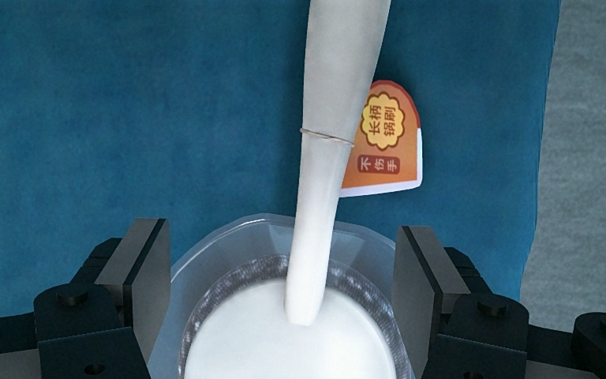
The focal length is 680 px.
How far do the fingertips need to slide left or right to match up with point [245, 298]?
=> 1.2 cm left
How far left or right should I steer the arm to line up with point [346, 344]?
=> 1.9 cm right
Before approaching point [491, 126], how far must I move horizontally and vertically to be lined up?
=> 7.2 cm right, then 1.3 cm up
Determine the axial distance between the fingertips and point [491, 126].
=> 8.6 cm
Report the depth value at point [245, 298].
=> 21.2 cm
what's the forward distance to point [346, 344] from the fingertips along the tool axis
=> 4.3 cm
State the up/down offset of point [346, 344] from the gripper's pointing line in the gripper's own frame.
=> 4.6 cm down
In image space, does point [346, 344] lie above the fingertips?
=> no
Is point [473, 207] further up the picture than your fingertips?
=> yes
